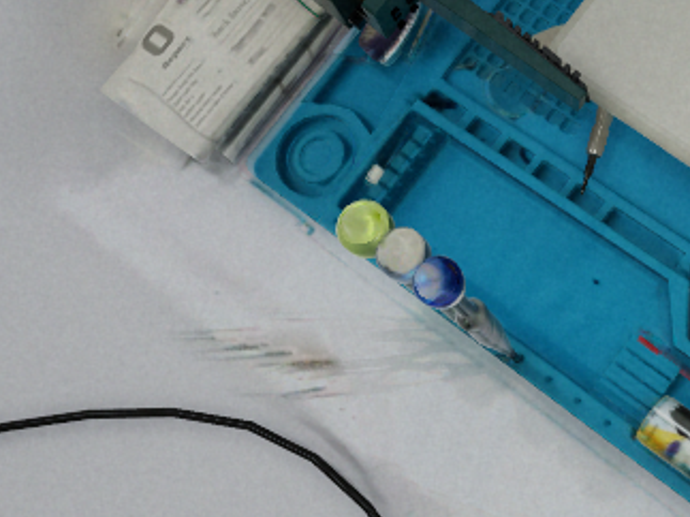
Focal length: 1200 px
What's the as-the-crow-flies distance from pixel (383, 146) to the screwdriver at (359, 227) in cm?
15.2 cm

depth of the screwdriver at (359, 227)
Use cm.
38.7 cm

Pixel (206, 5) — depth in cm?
57.9 cm

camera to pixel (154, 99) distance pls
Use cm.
57.2 cm

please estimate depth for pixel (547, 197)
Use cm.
50.0 cm

